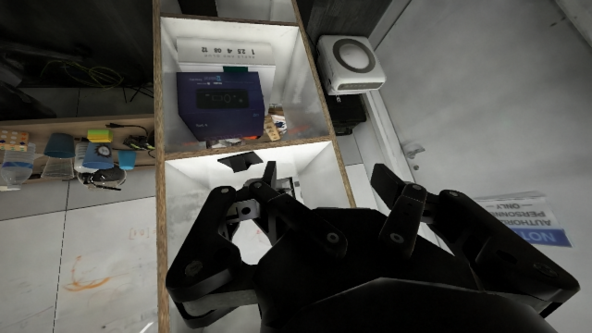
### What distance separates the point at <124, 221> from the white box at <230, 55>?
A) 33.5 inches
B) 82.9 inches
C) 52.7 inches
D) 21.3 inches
C)

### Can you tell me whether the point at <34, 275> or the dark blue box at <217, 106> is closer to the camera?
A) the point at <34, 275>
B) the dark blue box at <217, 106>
B)

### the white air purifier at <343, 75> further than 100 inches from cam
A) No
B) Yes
A)

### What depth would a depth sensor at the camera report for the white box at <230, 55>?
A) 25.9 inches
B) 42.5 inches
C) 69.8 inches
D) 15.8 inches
D)

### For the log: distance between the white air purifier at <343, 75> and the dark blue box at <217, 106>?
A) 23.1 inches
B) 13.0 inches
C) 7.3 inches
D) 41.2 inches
D)

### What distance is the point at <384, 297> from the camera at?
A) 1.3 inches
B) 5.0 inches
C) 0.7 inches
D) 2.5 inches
A)

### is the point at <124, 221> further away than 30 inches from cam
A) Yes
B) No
A)

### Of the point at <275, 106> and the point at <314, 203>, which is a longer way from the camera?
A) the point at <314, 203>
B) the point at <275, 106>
B)

